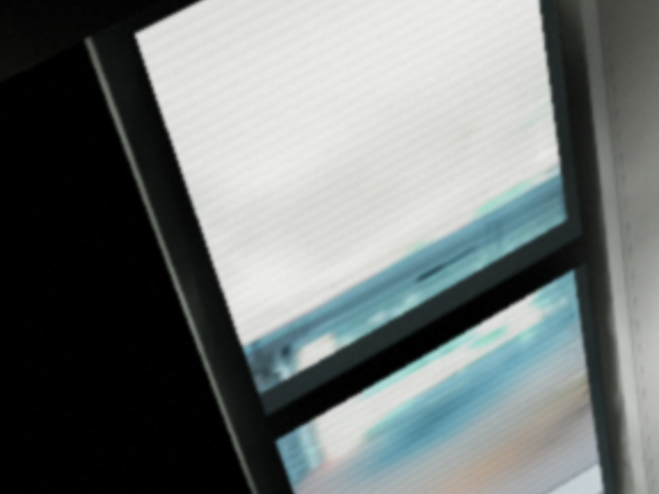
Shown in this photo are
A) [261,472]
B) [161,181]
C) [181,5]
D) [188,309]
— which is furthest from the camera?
[261,472]

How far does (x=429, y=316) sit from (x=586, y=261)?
25.2cm

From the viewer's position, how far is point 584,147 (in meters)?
2.101

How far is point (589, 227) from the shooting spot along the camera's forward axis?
2.199 meters

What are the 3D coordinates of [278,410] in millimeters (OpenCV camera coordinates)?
(-67, 213, 2092)

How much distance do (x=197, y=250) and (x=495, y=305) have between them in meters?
0.508

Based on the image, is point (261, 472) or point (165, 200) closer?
point (165, 200)

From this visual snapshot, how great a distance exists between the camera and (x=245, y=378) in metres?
2.026

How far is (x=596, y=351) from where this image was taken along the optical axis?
2.379m

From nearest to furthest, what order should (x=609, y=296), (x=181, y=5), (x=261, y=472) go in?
(x=181, y=5)
(x=261, y=472)
(x=609, y=296)

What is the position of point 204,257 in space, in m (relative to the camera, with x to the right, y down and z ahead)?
(-0.146, 0.012, 1.874)

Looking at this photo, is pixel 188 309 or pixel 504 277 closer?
pixel 188 309

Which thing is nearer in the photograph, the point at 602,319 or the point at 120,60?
the point at 120,60

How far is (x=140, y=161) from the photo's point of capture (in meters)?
1.746

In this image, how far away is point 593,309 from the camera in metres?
2.311

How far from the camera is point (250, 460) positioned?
2122 millimetres

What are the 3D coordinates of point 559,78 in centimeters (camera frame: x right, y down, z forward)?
(29.0, -21.2, 202.1)

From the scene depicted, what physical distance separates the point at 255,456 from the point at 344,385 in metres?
0.150

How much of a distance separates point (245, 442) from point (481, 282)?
0.385m

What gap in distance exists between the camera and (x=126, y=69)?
5.472 feet

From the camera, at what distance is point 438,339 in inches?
85.51

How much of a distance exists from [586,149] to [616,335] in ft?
1.250

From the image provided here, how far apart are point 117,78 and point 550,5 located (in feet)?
1.881
